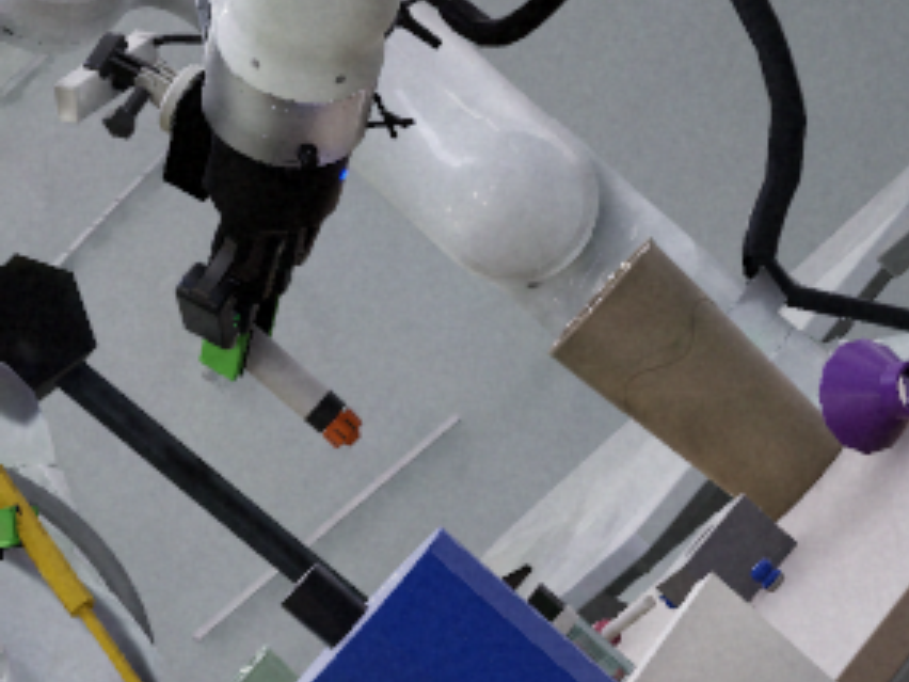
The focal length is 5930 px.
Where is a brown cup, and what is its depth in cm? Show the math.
Position in the image: (692, 379)
Edges: (659, 439), (749, 339)
Span in pixels = √((749 - 659)² + (439 - 339)²) = 135 px
Actual span ≈ 7.6 cm
Depth = focal length × actual span / span in pixels = 5930 × 7.6 / 135 = 333.8 cm
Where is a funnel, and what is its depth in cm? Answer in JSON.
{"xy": [865, 395], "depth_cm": 311.4}
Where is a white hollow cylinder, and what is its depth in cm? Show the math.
Position in the image: (292, 389)
Edges: (250, 347), (333, 419)
Span in pixels = √((333 - 250)² + (419 - 347)²) = 110 px
Actual span ≈ 6.0 cm
Depth = focal length × actual span / span in pixels = 5930 × 6.0 / 110 = 323.5 cm
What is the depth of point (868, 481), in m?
3.122
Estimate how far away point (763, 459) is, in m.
3.346
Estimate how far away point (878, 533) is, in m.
2.907
